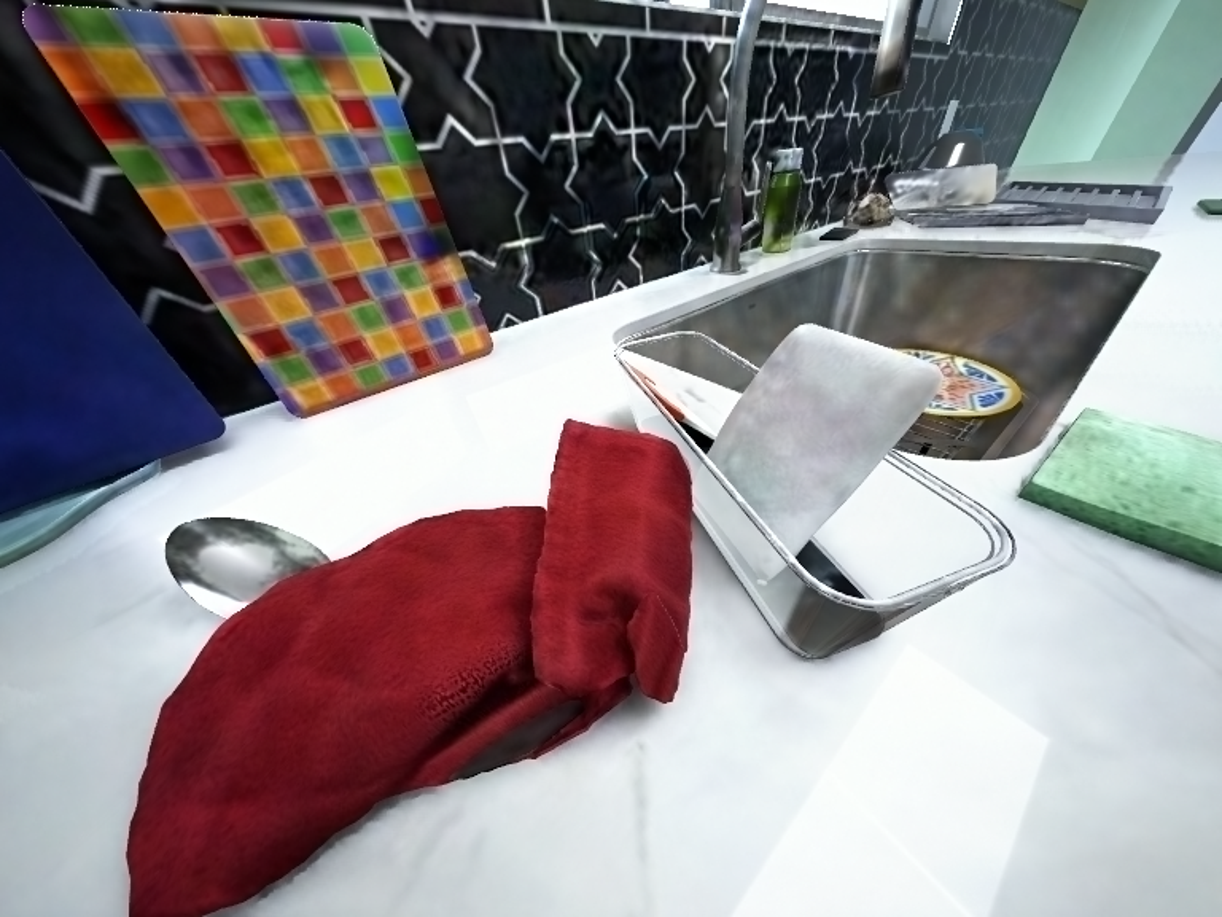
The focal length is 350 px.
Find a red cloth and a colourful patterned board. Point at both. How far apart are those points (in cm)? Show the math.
Red cloth: pixel (436, 698), depth ≈ 11.6 cm
Colourful patterned board: pixel (363, 287), depth ≈ 37.7 cm
Offset across the image ≈ 33.2 cm
Depth offset = 37.7 - 11.6 = 26.1 cm
Total distance = sqrt(offset across the image^2 + depth offset^2) = sqrt(33.2^2 + 26.1^2) = 42.2 cm
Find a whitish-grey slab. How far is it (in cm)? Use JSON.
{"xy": [860, 395], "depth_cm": 13.5}
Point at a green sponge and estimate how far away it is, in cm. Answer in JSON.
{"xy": [1157, 505], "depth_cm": 17.1}
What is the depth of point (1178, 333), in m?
0.317
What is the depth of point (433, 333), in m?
0.422
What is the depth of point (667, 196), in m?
0.613
